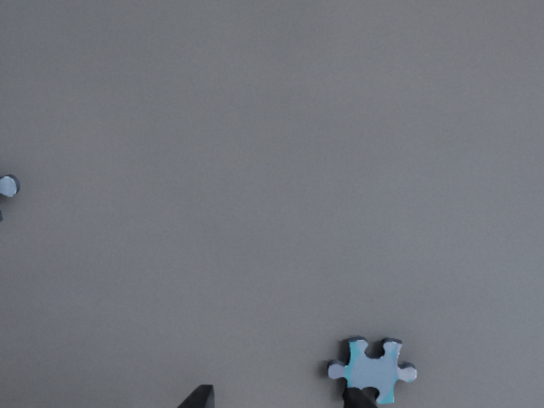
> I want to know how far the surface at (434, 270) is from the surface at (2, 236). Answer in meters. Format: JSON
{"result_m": 0.114}
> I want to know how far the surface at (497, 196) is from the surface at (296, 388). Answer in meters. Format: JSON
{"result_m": 0.077}
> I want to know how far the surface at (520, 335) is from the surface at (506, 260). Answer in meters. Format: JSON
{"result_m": 0.024}
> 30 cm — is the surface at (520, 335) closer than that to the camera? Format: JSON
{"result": true}
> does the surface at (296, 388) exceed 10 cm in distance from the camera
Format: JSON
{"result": true}
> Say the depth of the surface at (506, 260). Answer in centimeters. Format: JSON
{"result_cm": 13.5}
